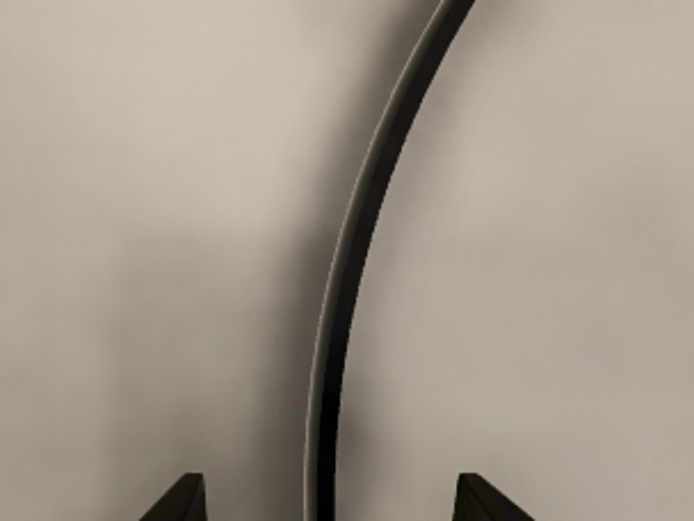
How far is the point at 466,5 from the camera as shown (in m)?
0.119

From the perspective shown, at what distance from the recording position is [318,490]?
0.114 metres

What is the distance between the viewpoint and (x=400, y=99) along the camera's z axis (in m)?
0.118

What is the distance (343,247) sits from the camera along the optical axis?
0.117m

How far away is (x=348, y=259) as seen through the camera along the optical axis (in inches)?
4.56
